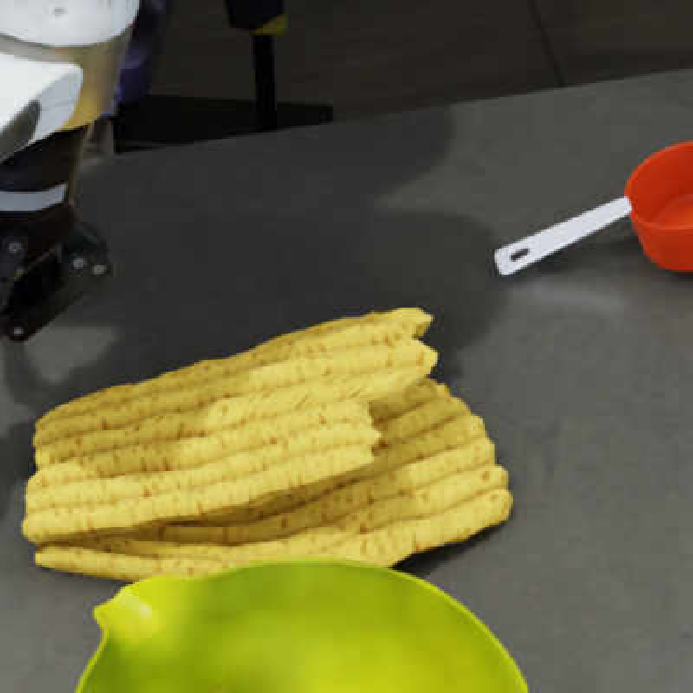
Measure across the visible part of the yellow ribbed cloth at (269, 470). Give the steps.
Real size ~ 22.0 cm
Endpoints: (35, 542), (469, 410)
Size in the image = sqrt((469 - 35)**2 + (542 - 410)**2) = 454 px
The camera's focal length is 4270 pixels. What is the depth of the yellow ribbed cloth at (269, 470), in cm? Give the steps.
Distance from the camera = focal length * real size / size in the image = 4270 * 22.0 / 454 = 206.9 cm
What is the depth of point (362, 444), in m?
1.89
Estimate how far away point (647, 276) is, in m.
2.08
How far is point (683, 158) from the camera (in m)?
2.09
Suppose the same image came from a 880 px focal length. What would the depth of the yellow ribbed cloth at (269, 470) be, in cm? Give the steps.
Distance from the camera = focal length * real size / size in the image = 880 * 22.0 / 454 = 42.6 cm
